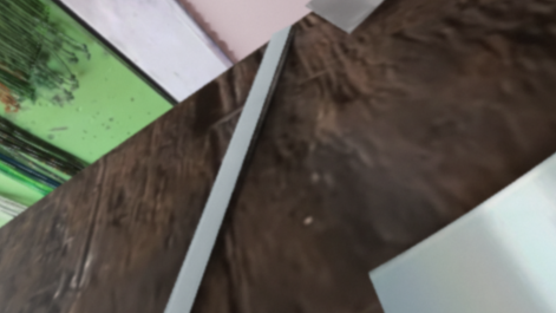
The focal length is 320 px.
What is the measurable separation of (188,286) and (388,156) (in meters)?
0.072

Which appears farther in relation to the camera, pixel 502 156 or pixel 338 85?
pixel 338 85

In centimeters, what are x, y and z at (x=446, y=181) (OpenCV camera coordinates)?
(4.2, 0.6, 8.1)

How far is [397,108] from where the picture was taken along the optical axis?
98 mm

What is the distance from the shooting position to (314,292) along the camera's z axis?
0.085 meters

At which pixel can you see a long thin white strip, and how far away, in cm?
[266,71], 14.2 cm

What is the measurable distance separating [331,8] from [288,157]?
0.072 metres

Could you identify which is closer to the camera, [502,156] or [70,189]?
[502,156]

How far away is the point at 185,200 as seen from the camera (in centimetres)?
12.9

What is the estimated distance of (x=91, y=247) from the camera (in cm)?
14.6

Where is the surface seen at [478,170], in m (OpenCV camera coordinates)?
(0.048, 0.003, 0.078)

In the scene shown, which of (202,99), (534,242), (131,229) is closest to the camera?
(534,242)

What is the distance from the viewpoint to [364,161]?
9.6 cm

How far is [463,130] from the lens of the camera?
84 millimetres

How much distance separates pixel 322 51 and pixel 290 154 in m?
0.049

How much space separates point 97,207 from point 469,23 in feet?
0.569

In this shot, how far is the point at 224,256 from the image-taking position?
10.5 cm

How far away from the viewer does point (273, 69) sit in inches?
5.50
